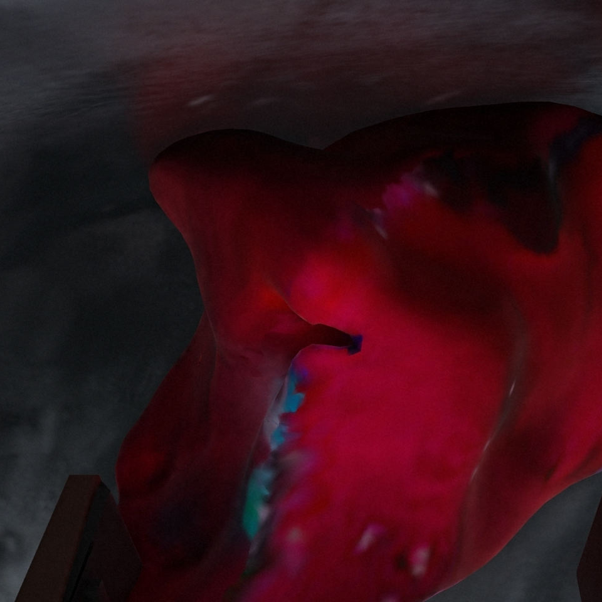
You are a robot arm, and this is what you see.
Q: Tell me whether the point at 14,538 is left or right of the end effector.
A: left
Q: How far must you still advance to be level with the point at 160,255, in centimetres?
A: 7.1
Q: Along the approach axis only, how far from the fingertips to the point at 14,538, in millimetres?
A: 38
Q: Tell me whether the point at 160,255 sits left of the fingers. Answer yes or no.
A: yes
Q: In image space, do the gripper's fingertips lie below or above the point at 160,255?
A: below
